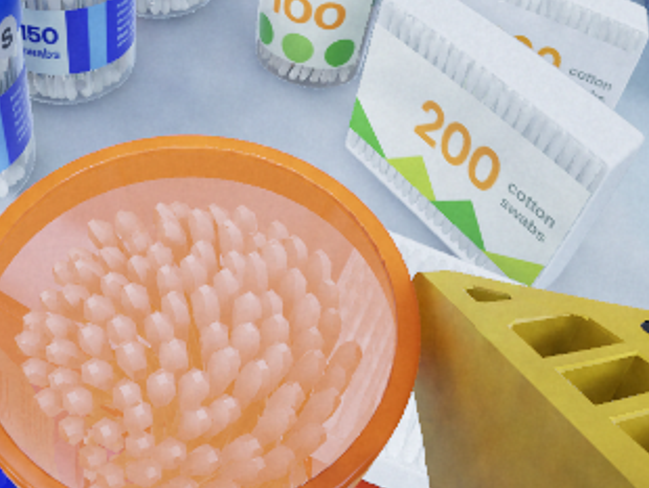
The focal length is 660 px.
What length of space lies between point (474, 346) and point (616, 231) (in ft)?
0.81

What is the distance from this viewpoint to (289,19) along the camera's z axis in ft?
0.95

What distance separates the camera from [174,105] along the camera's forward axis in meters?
0.29

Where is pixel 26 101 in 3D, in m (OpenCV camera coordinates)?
(-0.110, -0.051, 0.221)

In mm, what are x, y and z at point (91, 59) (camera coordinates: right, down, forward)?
(-100, -78, 262)

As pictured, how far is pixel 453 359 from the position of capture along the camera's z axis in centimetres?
8.6

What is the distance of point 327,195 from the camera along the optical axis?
0.11 m

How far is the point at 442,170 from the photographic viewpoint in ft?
0.82

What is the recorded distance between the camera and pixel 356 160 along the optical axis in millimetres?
293

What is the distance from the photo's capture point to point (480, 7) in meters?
0.28

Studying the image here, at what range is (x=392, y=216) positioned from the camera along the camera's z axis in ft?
0.90

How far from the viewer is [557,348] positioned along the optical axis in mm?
85

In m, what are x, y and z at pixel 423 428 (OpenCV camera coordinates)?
(0.016, 0.028, 0.098)
